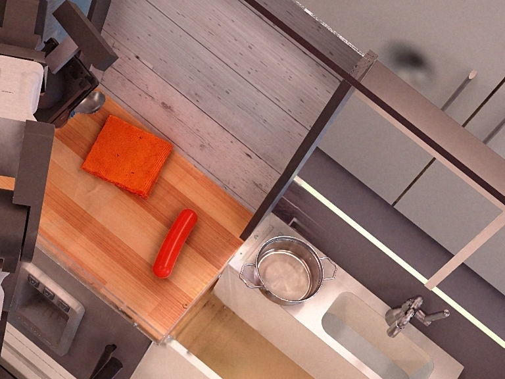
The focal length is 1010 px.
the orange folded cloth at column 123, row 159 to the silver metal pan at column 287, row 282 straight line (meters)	0.29
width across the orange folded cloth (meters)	0.10
